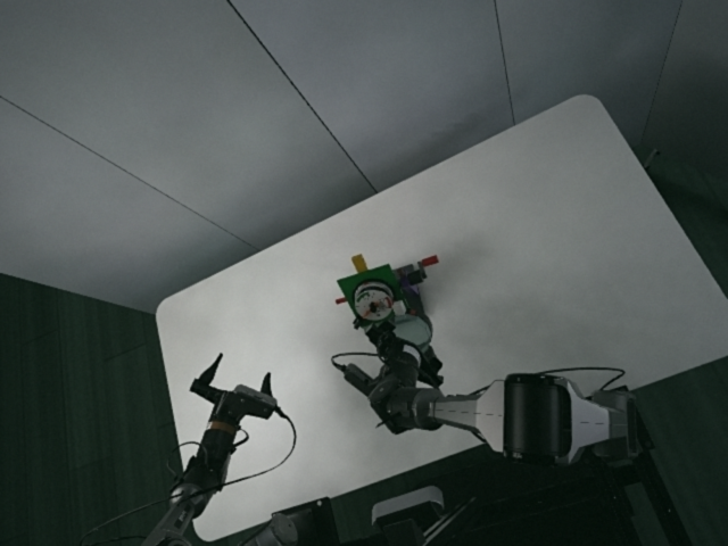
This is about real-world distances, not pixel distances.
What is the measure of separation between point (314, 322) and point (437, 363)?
0.381 metres

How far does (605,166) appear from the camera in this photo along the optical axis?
1083mm

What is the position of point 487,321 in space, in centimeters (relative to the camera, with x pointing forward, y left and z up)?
(108.3, -25.8, -10.1)

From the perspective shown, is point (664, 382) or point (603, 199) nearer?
point (603, 199)

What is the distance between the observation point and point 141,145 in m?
1.011

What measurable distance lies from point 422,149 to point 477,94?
19.8 cm

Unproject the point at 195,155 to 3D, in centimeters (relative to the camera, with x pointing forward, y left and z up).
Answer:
(108.5, 35.4, 24.7)

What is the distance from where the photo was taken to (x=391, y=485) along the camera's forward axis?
179.2 centimetres

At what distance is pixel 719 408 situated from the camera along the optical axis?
152.9 cm

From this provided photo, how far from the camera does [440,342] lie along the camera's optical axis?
110.5 centimetres

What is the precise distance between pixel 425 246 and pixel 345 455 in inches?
19.37

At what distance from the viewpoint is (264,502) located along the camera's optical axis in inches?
45.13

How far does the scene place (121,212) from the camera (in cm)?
115.9

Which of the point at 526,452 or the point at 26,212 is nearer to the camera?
the point at 526,452

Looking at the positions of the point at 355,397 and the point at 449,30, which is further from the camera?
the point at 355,397

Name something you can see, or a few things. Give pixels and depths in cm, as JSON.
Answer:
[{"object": "stand", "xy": [386, 272], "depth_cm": 104.7}, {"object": "dial", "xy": [383, 298], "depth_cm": 104.5}]

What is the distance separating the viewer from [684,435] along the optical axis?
5.057 ft

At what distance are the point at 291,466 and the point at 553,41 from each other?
43.08 inches
